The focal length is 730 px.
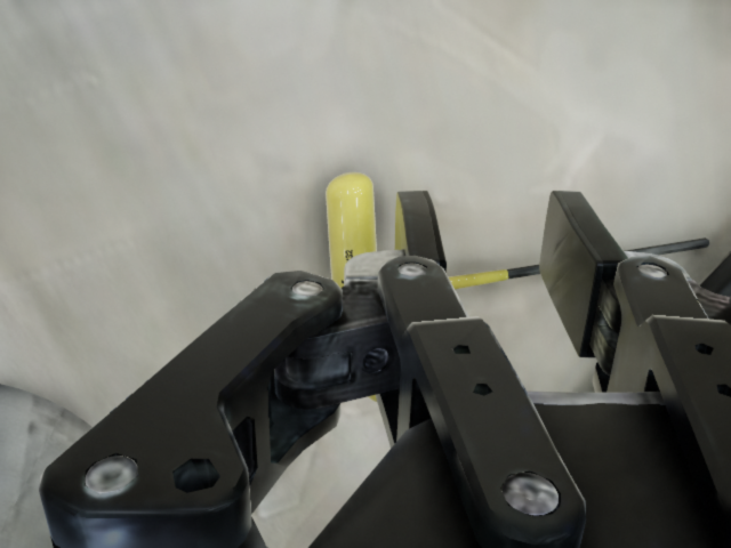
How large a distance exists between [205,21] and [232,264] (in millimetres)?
71

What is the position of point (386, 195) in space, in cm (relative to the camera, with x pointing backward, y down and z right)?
(-21.2, -2.3, 0.6)

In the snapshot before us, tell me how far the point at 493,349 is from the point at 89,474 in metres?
0.052

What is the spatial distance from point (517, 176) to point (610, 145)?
0.027m

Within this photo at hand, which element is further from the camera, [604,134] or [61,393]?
[61,393]

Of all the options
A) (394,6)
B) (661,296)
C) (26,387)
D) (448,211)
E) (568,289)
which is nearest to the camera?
(661,296)

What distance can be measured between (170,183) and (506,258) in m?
0.102

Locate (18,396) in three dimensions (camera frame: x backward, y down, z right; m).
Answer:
(-0.243, 0.041, -0.115)

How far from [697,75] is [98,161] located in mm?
166

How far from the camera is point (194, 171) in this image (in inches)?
8.18

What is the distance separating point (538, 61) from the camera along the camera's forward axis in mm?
194

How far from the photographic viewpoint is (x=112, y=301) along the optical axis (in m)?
0.229

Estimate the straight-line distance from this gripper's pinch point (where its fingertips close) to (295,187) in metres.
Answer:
0.063

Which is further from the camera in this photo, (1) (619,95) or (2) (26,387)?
(2) (26,387)

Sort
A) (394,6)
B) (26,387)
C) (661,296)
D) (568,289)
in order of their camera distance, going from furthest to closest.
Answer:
(26,387) → (394,6) → (568,289) → (661,296)

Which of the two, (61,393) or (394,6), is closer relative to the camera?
(394,6)

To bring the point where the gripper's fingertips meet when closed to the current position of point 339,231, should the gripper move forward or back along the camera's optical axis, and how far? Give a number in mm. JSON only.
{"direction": "forward", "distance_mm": 32}

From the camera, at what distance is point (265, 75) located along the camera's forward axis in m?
0.195

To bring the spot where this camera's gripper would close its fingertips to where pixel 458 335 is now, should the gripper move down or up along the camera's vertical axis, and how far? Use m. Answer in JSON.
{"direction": "down", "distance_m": 0.019}

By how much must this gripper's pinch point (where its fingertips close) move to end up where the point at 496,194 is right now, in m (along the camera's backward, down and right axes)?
(-0.041, -0.012, 0.010)

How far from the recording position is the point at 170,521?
3.08 inches

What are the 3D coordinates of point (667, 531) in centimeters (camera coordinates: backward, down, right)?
(-7.9, 2.8, 3.3)

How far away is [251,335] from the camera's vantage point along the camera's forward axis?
0.108 m

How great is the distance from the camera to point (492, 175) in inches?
8.26

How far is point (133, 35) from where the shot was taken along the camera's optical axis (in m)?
0.189

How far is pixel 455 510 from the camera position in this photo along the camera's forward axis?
82 mm

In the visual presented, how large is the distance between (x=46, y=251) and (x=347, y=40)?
11.0 centimetres
